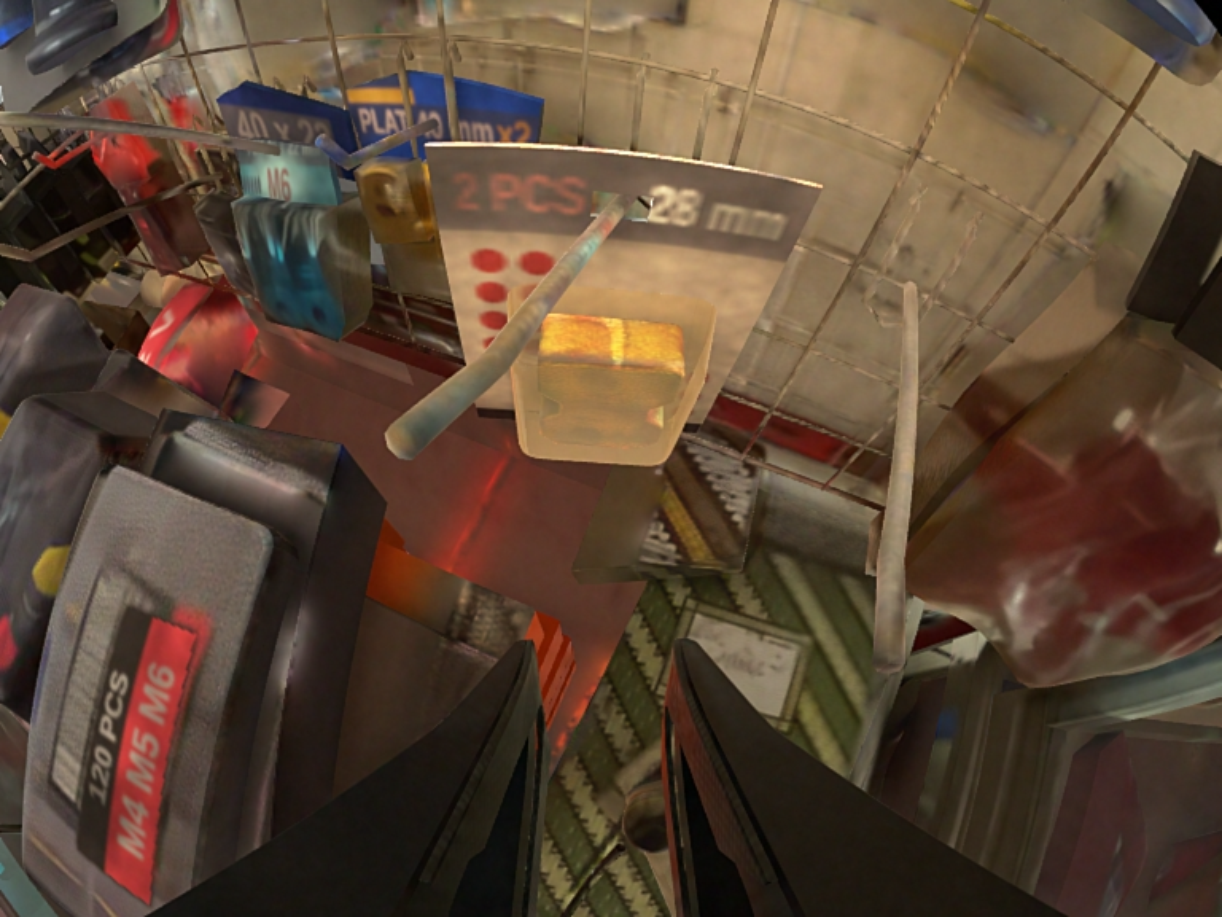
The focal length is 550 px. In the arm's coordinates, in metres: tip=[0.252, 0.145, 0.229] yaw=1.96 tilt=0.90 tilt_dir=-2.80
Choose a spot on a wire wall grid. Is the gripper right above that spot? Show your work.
Wire wall grid: at (1049, 226)
Where the gripper would land: (583, 710)
Gap right in the image ≈ 0.131 m
Gap up in the image ≈ 0.101 m
Image right, in the arm's axes = (cos(yaw), sin(yaw)) = (cos(1.96), sin(1.96)) = (-0.379, 0.925)
Image up, in the arm's axes = (-sin(yaw), cos(yaw)) = (-0.925, -0.379)
Move = gap right * image right + gap up * image up = 0.131 * (-0.379, 0.925) + 0.101 * (-0.925, -0.379) = (-0.143, 0.083) m
Target = tip + move = (0.252, 0.145) + (-0.143, 0.083) = (0.109, 0.228) m
Length of the move = sqrt((-0.143)^2 + 0.083^2) = 0.165 m
Lined up (within 0.02 m)? 0.165 >= 0.02, so no
